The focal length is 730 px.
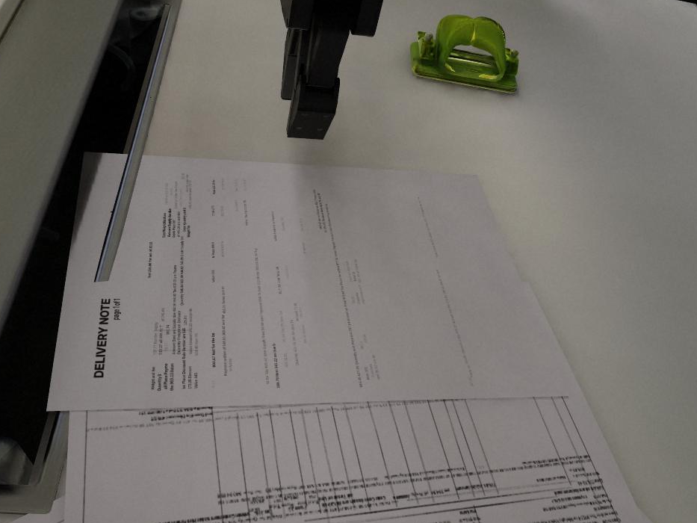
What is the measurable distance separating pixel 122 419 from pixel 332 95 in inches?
9.49

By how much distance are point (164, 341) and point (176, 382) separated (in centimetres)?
2.9

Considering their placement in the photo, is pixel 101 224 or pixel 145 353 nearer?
pixel 145 353

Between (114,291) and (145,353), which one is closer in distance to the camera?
(145,353)

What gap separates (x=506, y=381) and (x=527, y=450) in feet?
0.150

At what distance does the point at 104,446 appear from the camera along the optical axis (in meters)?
0.365

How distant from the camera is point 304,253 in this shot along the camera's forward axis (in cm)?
48.5

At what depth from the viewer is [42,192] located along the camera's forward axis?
416 millimetres

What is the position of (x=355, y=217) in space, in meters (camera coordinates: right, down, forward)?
(0.005, -0.032, 0.520)

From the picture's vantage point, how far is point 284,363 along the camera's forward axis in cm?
41.9

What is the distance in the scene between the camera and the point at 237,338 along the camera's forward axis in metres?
0.426

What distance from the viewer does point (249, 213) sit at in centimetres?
50.2

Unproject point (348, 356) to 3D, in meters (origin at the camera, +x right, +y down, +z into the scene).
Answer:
(0.000, 0.057, 0.431)

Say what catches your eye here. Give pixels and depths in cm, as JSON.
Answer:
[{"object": "green hole punch", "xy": [503, 60], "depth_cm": 66.6}, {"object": "white printed sheet", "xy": [351, 314], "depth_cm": 45.4}]

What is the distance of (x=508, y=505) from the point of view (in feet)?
1.261

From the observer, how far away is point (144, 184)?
0.502 meters

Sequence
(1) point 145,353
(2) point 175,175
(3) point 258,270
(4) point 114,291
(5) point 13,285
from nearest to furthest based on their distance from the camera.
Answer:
(5) point 13,285
(1) point 145,353
(4) point 114,291
(3) point 258,270
(2) point 175,175

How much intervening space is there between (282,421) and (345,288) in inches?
4.27
